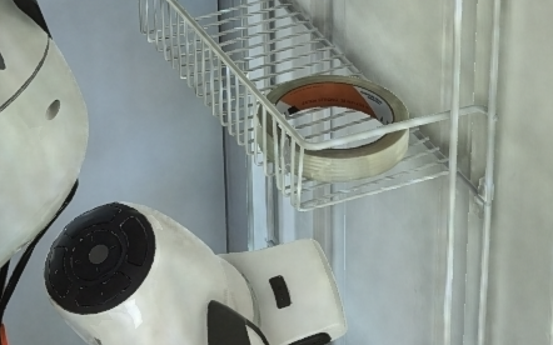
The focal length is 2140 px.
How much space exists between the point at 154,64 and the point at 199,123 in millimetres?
117

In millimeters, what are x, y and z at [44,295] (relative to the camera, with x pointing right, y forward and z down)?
(-266, 2454, 141)

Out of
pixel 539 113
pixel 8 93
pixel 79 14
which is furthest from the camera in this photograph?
pixel 79 14

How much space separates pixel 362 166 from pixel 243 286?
12.8 cm

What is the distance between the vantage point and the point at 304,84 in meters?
1.423

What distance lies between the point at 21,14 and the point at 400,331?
0.582 m

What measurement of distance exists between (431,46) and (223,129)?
113.8cm

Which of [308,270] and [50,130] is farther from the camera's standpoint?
[308,270]

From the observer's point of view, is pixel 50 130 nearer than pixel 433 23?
Yes

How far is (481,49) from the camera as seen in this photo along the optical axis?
4.294ft

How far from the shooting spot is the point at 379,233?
5.040ft

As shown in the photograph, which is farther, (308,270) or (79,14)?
(79,14)

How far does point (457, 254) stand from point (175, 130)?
3.443 feet

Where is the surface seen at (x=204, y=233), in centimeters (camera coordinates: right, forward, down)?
(-8.6, 256.7, 7.3)

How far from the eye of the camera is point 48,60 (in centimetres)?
105.8

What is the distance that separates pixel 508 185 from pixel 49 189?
0.366 meters

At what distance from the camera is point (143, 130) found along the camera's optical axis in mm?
2428

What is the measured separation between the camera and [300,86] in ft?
4.659

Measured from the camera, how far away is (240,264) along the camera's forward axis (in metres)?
1.309

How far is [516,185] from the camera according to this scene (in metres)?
1.317

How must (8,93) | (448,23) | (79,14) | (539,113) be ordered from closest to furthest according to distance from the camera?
1. (8,93)
2. (539,113)
3. (448,23)
4. (79,14)

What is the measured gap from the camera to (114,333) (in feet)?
3.836

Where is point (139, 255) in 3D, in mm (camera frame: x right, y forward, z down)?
(-75, 1172, 46)
